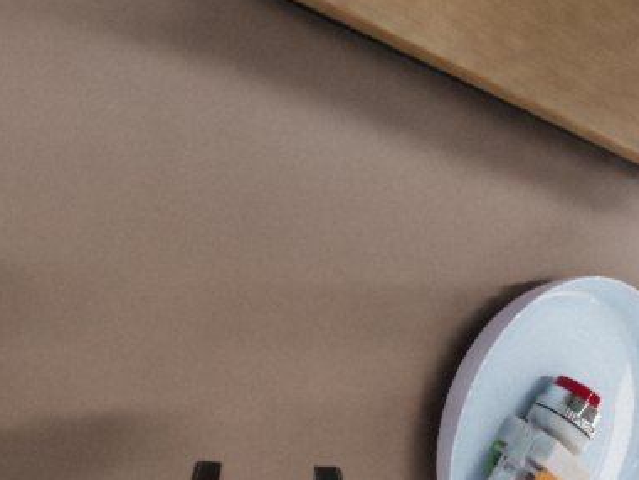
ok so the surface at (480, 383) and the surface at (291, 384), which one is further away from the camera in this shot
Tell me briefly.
The surface at (480, 383) is the farther one.

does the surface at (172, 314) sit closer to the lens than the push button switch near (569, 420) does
yes

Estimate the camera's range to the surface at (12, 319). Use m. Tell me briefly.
0.168 meters, roughly.

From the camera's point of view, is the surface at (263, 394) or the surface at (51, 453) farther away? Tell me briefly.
The farther one is the surface at (263, 394).

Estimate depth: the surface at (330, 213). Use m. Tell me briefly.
About 0.226 meters.

